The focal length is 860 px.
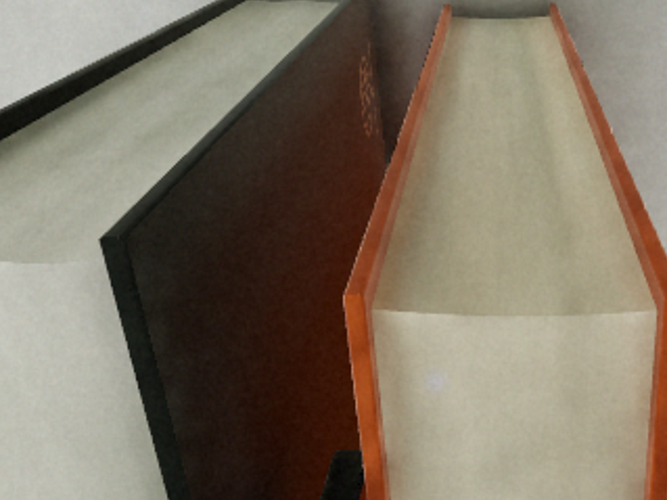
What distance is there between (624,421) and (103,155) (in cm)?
9.8

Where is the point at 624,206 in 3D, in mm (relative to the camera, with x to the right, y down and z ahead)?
(46, -7, 131)

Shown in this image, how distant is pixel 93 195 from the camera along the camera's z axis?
139 mm

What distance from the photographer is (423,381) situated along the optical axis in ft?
0.370

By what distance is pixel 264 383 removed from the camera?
162 millimetres

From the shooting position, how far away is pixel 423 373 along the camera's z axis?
112 mm

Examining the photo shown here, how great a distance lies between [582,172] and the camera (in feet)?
0.505

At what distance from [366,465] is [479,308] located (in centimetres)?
2.7

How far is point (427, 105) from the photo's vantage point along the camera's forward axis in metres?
0.203

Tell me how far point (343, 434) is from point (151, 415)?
126mm

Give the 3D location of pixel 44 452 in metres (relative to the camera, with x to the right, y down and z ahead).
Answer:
(-0.040, 0.029, 0.128)

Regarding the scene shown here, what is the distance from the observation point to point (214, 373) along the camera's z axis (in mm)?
135

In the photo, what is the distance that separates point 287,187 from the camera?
7.36 inches

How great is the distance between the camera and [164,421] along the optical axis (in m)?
0.117

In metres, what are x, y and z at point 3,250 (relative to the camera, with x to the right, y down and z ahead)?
(-0.042, 0.000, 0.119)
